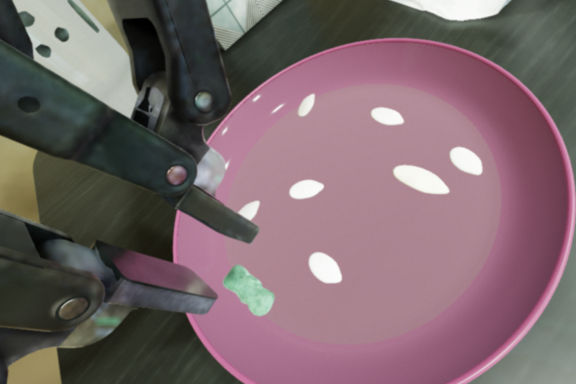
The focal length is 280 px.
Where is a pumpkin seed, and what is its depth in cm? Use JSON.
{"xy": [332, 275], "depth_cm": 12.5}
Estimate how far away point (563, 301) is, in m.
0.098
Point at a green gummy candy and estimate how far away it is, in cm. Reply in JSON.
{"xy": [254, 288], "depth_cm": 13.1}
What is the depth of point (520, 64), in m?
0.152
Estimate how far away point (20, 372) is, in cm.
48.6
